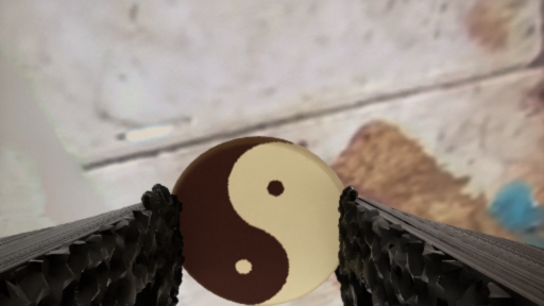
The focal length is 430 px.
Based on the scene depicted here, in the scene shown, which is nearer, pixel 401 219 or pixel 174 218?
pixel 401 219

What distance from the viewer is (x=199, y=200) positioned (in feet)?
0.304

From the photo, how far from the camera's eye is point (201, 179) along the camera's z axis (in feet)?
0.300

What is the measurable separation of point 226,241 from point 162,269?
0.017 metres

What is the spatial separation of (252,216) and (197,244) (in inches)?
0.56

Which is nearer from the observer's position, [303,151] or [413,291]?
[413,291]

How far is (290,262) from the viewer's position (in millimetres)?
96

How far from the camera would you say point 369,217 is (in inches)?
2.66

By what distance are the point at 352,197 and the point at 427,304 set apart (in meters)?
0.039

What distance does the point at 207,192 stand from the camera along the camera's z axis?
0.092 meters

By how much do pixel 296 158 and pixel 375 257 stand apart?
0.033m

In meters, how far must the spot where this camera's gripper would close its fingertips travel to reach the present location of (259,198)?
0.008

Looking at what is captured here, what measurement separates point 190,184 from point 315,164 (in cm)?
2.7

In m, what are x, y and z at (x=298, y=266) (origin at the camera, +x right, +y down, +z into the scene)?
(0.006, 0.025, 0.096)

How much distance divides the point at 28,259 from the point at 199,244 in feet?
0.182

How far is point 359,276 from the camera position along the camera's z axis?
0.238ft

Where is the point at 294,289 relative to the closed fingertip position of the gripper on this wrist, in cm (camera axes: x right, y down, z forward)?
(0.8, 1.6, 0.1)

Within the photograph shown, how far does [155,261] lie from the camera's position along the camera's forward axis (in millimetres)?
78

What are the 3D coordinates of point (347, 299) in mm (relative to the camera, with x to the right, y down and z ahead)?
(15, 29, 86)

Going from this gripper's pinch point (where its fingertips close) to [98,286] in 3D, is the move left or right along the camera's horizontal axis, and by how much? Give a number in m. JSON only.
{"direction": "left", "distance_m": 0.019}

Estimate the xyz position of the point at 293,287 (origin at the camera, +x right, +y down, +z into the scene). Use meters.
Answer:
(0.005, 0.031, 0.098)

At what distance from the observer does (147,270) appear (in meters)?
0.072

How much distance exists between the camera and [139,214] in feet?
0.229

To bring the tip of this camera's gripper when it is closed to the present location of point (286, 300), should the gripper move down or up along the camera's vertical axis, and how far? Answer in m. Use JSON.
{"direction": "down", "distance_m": 0.018}
